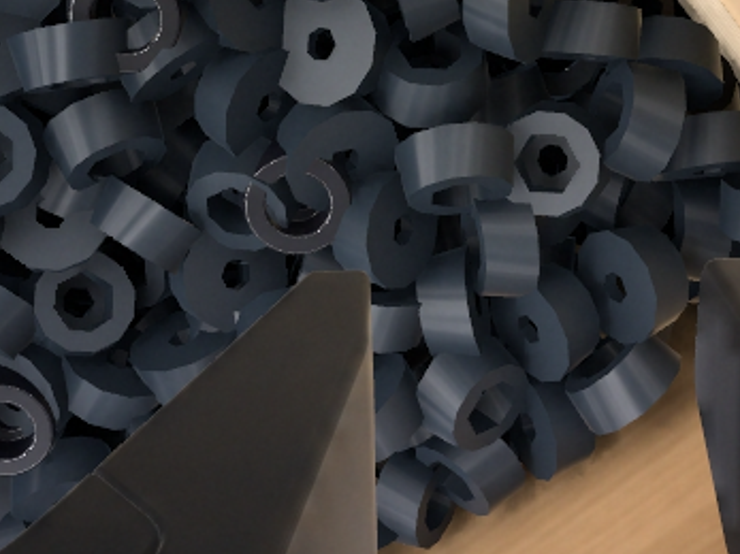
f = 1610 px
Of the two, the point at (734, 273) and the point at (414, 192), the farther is the point at (414, 192).
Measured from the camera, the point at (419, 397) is 217mm away.
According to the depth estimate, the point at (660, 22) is 207mm from the camera.
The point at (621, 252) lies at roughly 210mm from the camera.
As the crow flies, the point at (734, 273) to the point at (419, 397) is 116mm.
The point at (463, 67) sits 203mm from the camera.
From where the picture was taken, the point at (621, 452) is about 221mm away.
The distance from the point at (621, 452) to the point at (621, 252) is 30mm.
